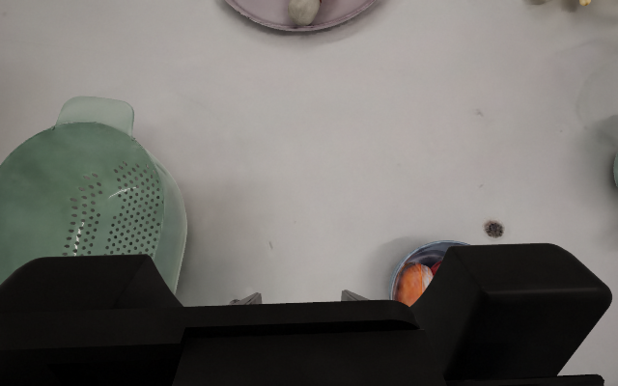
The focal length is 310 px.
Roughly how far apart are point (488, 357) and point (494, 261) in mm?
17

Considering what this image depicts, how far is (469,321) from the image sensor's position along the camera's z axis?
4.7 centimetres

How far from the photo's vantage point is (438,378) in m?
0.03

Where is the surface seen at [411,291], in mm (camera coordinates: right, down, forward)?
(94, 91, 284)

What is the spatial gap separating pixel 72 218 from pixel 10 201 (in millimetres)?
64

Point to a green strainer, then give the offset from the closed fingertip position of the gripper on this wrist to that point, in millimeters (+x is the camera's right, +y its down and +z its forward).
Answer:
[43,206], offset (-286, -39, 182)

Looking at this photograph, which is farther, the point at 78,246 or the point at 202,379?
the point at 78,246

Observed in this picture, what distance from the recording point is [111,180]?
1.221ft

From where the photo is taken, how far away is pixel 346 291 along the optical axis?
0.482 ft

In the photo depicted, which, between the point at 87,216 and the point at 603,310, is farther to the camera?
the point at 87,216

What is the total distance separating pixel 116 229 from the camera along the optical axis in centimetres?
37.3

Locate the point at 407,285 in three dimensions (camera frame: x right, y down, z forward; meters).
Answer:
(0.092, 0.086, 0.289)

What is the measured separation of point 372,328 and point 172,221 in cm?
28.3

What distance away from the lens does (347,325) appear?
38 millimetres

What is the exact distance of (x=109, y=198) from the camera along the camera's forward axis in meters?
0.38

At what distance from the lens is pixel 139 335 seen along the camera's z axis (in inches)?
1.42

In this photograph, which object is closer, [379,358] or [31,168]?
[379,358]

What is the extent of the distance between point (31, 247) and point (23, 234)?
0.054ft
